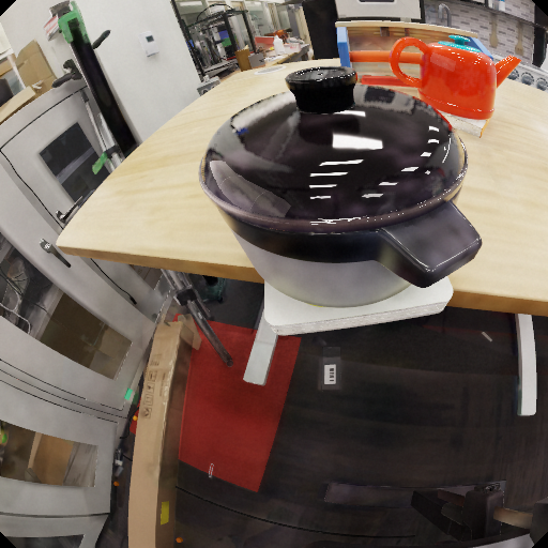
Identify whichever of the red teapot seen at 468,77 and the point at 344,297 lies farther from the camera. Answer: the red teapot seen at 468,77
Which of the point at 320,103 and the white book seen at 285,314 is the camera farther from? Answer: the white book seen at 285,314
Tell me the distance from the viewpoint to the pot seen at 361,265. Answer: 3.5 inches
The point at 133,442 or the point at 465,395, farther from camera? Answer: the point at 133,442
Distance from camera: which is greater, the point at 180,157 or the point at 140,361? Answer: the point at 140,361
Guess how far the point at 287,377 is from the lens. Answer: 34.7 inches
